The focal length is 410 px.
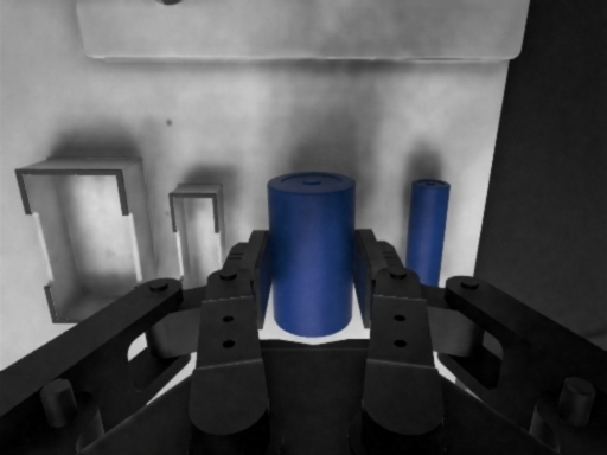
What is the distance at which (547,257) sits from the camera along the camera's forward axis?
0.612ft

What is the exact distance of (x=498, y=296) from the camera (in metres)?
0.10

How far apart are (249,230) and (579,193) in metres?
0.14

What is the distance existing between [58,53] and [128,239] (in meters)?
0.08

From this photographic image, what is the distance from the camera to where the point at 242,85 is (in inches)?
6.13

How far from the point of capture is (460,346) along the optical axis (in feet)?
0.36

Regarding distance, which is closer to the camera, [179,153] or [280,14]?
[280,14]

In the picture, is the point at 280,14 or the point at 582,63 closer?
the point at 280,14

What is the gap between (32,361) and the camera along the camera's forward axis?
8.3 centimetres

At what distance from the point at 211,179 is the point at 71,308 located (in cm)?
8.5

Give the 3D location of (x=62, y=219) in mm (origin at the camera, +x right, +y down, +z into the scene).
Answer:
(-103, -3, 172)

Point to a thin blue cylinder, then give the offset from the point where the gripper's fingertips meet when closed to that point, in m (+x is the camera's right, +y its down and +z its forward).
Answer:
[429,255], offset (0.047, -0.001, 0.006)

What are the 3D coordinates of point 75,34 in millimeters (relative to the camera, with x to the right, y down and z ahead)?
(-84, -71, 150)

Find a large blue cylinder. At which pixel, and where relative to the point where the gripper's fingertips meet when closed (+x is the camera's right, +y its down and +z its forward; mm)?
[326,250], offset (5, -4, -13)

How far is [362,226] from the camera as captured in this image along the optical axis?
17.5cm

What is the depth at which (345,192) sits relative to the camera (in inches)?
5.53

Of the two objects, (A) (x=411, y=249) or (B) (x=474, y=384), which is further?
(A) (x=411, y=249)

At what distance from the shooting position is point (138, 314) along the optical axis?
9.9cm

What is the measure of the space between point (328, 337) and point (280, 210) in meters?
0.08
